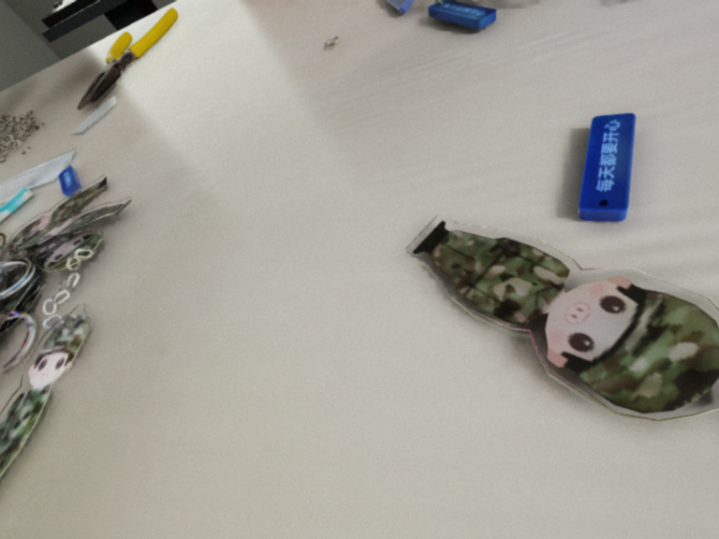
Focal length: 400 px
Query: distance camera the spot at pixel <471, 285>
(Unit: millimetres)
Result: 83
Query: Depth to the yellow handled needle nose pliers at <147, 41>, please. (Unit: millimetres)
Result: 314
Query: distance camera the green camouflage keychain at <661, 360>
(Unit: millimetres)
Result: 60
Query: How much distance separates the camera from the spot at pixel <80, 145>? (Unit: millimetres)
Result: 250
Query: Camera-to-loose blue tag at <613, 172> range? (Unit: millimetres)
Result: 86
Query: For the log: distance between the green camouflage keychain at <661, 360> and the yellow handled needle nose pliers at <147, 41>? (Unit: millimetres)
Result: 381
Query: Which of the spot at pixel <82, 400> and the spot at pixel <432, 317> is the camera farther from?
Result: spot at pixel <82, 400>
